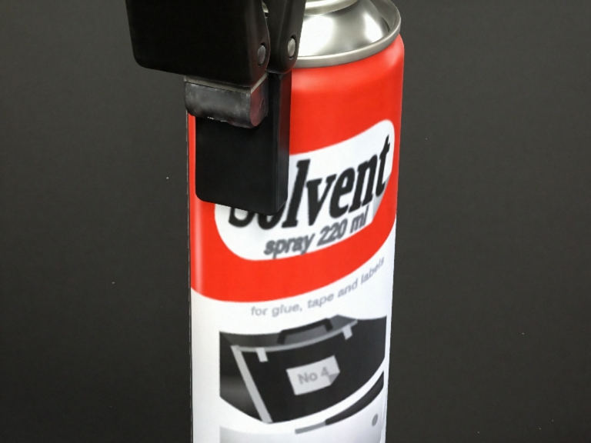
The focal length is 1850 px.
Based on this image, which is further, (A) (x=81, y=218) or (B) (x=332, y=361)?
(A) (x=81, y=218)

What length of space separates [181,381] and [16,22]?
292 mm

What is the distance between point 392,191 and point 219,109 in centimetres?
6.3

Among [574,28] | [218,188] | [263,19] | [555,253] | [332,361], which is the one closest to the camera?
[263,19]

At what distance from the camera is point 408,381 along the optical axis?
0.60 metres

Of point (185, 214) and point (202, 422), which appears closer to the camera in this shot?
point (202, 422)

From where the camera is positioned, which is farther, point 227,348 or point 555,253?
point 555,253

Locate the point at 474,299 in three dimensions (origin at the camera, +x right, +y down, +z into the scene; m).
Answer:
(0.063, 0.027, 0.648)

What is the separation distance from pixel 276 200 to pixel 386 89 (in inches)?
1.46

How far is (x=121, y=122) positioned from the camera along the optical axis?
2.486ft

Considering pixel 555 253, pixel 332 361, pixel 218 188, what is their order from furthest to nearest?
1. pixel 555 253
2. pixel 332 361
3. pixel 218 188

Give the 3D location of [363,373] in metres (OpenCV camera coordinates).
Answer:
(0.017, 0.039, 0.470)

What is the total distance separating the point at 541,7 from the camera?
0.87 metres

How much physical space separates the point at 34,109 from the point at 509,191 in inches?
7.90

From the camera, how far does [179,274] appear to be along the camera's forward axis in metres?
0.66

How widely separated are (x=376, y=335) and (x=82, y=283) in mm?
206

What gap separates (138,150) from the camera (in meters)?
0.74

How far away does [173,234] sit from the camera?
0.68 m

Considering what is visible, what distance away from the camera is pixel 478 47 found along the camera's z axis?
82.7 cm

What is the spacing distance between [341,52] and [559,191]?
30.8 centimetres

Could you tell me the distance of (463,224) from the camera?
69.2 cm

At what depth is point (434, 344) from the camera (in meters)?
0.62

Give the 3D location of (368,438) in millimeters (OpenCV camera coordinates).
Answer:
(19, 57, 484)
